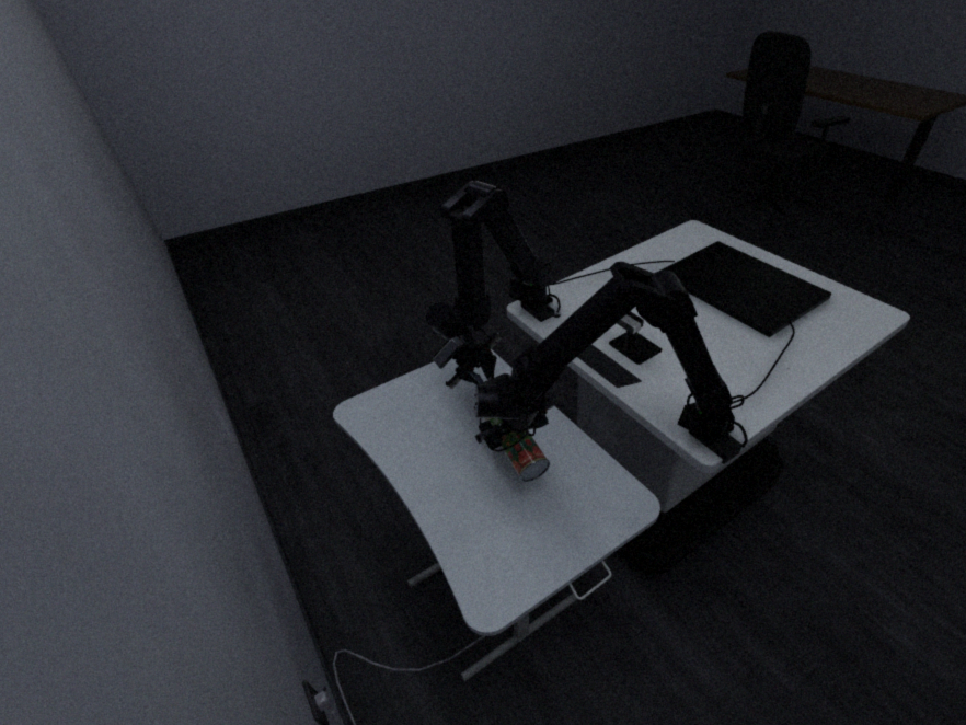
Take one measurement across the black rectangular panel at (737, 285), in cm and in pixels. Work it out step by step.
Physical span ≈ 38.0 cm
Opposite edges: (680, 260), (802, 315)
Apparent span = √((802 - 680)² + (315 - 260)²) = 134 px
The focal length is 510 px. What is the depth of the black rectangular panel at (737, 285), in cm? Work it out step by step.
Distance = focal length × physical span / apparent span = 510 × 38.0 / 134 = 144.6 cm
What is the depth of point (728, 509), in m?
1.648
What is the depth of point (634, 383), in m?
1.178
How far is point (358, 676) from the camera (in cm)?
142.2
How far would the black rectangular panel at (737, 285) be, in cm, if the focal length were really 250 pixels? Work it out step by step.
Distance = focal length × physical span / apparent span = 250 × 38.0 / 134 = 70.9 cm
